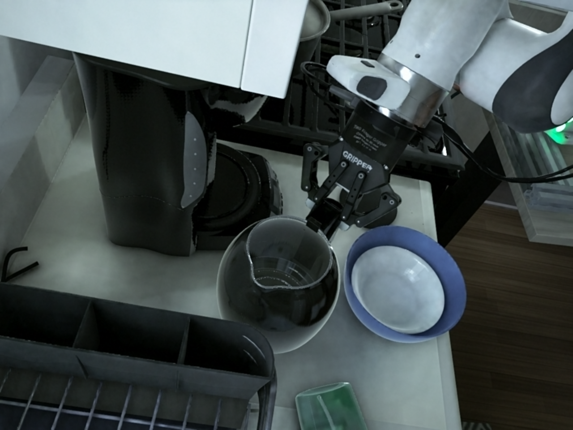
how far between the cutlery caddy at column 80, row 345 and the coffee pot at column 298, row 291 22.0 cm
How far back from the lens is the thin black bent rod at column 21, row 249? I'd say 60.5 cm.
Please verify whether the lens is less than 100 cm from the cutlery caddy at column 80, row 345. Write 1 for yes and 0 for no. 1
How much distance separates the camera from the coffee pot at column 298, row 291? Roughly 51.9 cm.
